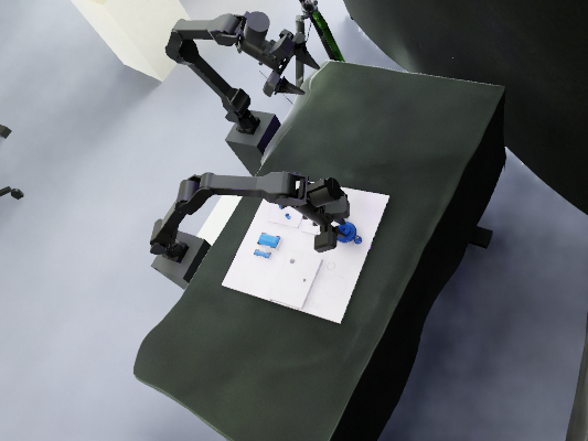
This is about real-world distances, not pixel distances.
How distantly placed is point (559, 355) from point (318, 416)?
1019 mm

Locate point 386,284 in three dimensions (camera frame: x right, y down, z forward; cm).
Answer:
(23.8, 16.6, 134.0)

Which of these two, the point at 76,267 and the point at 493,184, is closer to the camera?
the point at 493,184

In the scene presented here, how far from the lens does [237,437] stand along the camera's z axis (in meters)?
1.282

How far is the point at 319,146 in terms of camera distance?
164.4 cm

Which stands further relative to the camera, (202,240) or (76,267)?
(76,267)

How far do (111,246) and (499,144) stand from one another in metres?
2.045

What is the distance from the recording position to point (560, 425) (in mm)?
1687

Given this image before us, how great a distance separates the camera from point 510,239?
6.713 feet

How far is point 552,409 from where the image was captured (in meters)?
1.717

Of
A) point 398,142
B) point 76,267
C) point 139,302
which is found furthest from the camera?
point 76,267

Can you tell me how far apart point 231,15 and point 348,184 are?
0.561 meters

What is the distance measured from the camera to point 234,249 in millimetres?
1565

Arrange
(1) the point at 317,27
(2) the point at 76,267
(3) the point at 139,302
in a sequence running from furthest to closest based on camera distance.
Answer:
(2) the point at 76,267 > (3) the point at 139,302 > (1) the point at 317,27

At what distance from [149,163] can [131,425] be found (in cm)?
144.6

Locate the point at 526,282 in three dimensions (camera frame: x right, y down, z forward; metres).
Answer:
(0.871, 0.233, 1.944)

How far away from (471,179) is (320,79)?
24.95 inches

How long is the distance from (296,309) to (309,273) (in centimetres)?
10.1

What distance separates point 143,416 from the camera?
2.248 metres

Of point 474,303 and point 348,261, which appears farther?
point 474,303

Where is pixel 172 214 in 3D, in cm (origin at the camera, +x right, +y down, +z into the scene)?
(-32.1, -1.6, 138.3)

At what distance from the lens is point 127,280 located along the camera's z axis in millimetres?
2656

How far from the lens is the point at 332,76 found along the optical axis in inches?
69.79
